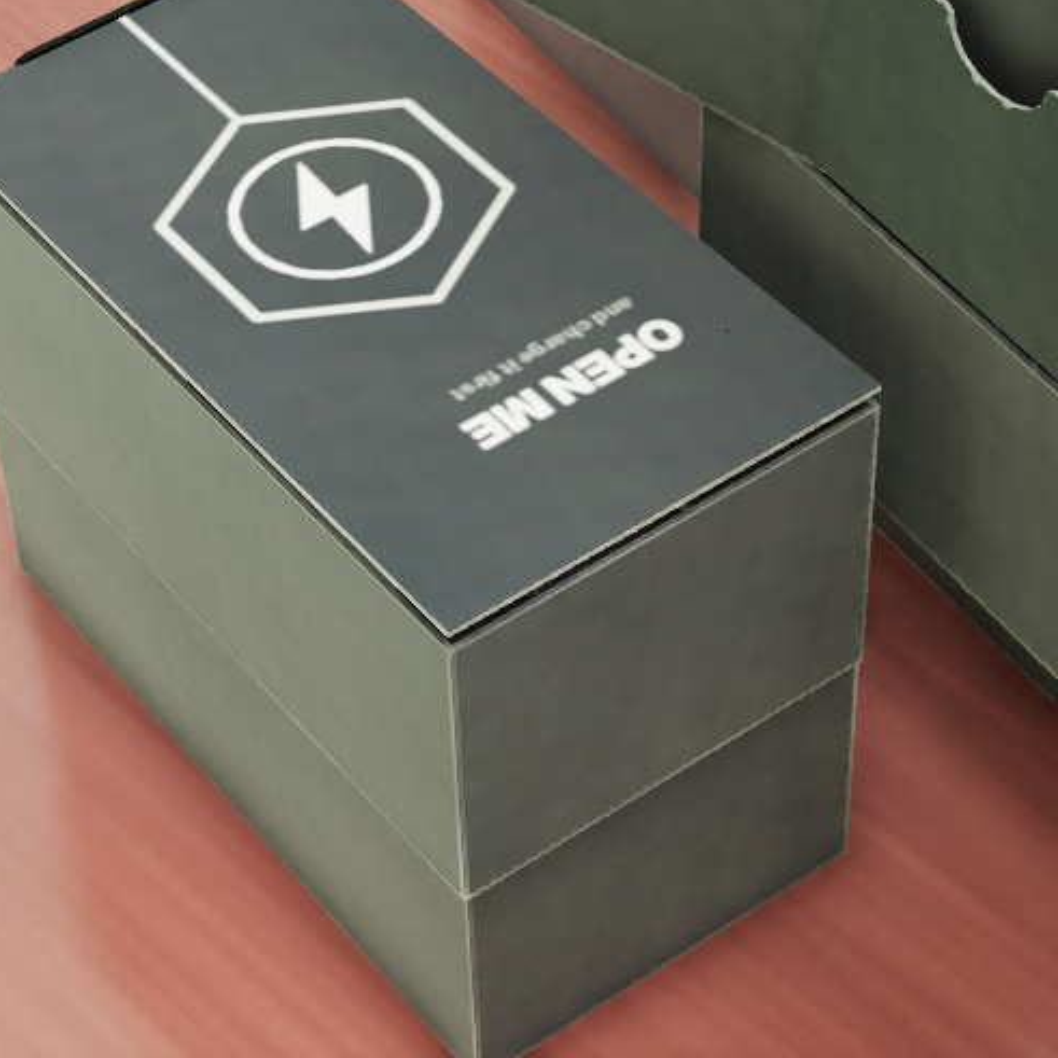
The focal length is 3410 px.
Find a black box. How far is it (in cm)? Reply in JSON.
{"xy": [328, 464], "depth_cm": 59.4}
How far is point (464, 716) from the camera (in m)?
0.58
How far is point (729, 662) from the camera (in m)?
0.62
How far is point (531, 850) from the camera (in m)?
0.62
